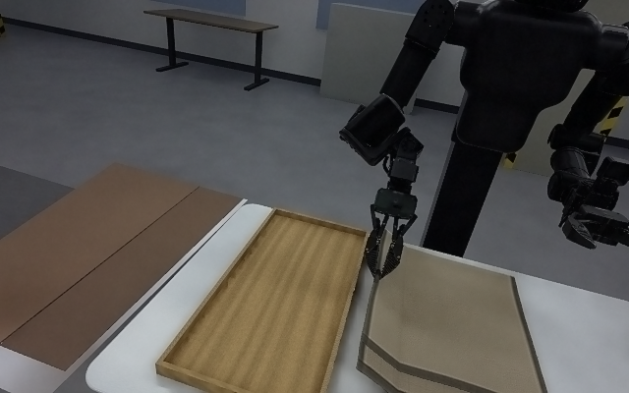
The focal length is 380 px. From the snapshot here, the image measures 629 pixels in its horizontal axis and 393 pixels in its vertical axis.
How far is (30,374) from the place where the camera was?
136.4cm

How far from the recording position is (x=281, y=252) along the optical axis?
0.88 meters

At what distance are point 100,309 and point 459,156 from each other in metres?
1.58

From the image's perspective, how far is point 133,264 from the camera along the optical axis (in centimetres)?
189.8

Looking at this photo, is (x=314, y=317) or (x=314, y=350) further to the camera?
(x=314, y=317)

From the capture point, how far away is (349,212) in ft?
8.45

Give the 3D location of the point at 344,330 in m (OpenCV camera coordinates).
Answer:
(0.056, 0.251, 0.711)

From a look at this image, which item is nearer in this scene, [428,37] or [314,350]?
[314,350]

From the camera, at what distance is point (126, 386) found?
0.57m

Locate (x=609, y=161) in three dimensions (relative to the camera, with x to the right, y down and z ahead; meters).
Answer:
(0.586, -0.069, 0.752)

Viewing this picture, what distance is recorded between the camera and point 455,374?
64.9 cm

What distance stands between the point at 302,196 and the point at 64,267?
57.00 inches

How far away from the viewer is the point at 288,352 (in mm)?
646

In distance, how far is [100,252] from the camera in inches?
76.53

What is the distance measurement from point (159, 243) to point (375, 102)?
1676 mm

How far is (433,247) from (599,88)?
721mm

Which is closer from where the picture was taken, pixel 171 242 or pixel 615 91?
pixel 615 91
